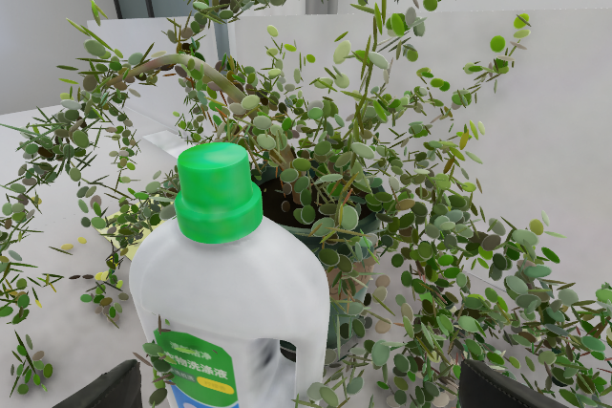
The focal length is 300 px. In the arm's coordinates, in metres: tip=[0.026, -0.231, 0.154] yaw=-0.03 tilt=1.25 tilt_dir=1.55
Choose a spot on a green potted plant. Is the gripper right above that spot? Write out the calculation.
Green potted plant: pixel (301, 189)
Going straight down, the gripper lands: below the picture
Error right in the picture ≈ 0.012 m
Error up in the picture ≈ 0.132 m
Picture right, in the arm's axes = (cos(yaw), sin(yaw)) = (cos(-0.03), sin(-0.03)) = (1.000, -0.030)
Picture up, in the arm's axes = (-sin(yaw), cos(yaw)) = (0.030, 1.000)
Move = error right × picture right + error up × picture up = 0.012 × (1.000, -0.030) + 0.132 × (0.030, 1.000) = (0.016, 0.132) m
Target = tip + move = (0.026, -0.231) + (0.016, 0.132) = (0.042, -0.099) m
Distance to move = √(0.016² + 0.132²) = 0.133 m
Lined up (within 0.02 m)? 0.133 ≥ 0.02, so no
